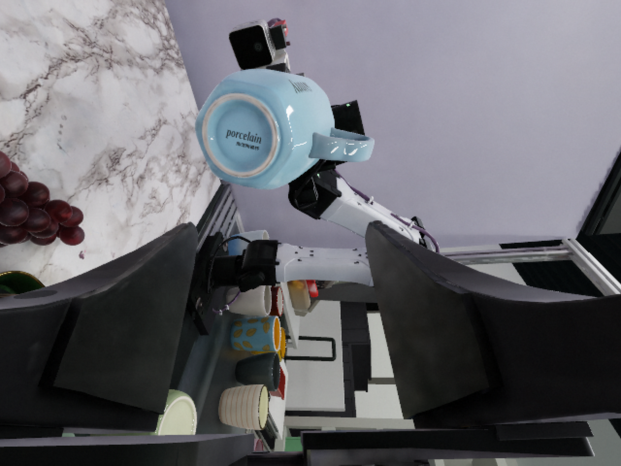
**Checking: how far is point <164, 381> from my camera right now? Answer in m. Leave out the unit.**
0.110

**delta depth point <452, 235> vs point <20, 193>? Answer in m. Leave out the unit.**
0.730

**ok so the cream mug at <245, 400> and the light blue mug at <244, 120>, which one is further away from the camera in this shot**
cream mug

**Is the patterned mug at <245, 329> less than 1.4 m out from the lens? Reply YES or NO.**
YES

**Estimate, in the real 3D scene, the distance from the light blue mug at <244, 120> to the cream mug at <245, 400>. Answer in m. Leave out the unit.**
0.661

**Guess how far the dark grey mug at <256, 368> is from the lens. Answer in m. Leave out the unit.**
0.774

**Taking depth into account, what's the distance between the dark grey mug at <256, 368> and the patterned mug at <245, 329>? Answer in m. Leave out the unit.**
0.101

